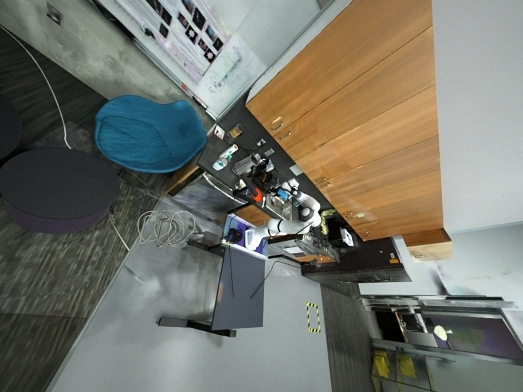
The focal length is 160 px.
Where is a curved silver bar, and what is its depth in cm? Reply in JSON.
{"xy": [203, 192], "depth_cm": 166.7}
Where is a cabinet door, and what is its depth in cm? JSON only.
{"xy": [306, 81], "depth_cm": 108.3}
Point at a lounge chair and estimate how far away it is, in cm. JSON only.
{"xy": [126, 123], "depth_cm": 147.6}
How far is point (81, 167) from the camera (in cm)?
113.3
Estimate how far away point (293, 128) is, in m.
1.356
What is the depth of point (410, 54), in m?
0.932
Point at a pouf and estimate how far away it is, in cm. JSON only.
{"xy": [35, 185], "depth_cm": 95.3}
